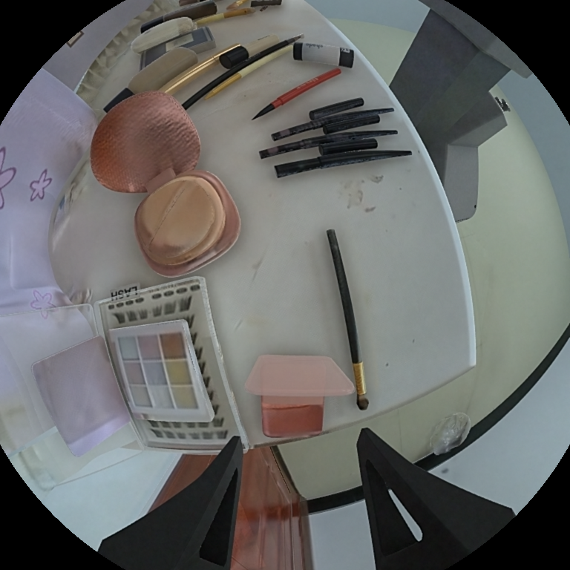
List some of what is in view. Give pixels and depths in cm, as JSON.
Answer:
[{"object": "small makeup palette", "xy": [142, 367], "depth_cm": 13.1}, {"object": "black eyeliner cap", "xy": [324, 112], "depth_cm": 14.2}, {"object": "pink blush compact", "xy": [298, 379], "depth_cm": 9.2}]

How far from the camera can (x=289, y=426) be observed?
0.448 ft

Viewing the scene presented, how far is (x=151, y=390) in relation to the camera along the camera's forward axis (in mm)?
131

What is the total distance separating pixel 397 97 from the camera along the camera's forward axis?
11.95 inches

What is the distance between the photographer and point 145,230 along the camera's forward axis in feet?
0.39

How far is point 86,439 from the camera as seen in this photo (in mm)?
84

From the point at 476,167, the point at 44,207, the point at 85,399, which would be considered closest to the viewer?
the point at 85,399

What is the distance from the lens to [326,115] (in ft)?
0.48

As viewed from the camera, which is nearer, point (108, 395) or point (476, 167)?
point (108, 395)

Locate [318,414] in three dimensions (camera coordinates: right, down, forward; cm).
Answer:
(2.3, 9.0, 13.7)

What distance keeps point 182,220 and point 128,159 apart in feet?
0.22

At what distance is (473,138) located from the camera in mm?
366

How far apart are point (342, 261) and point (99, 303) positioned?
19.2 cm

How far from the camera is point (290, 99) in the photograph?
147 millimetres

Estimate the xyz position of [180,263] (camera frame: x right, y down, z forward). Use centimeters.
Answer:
(-6.5, -1.4, 12.9)

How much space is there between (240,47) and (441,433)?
59.45 inches

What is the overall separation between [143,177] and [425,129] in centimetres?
49.9

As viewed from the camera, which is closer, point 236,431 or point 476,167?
point 236,431
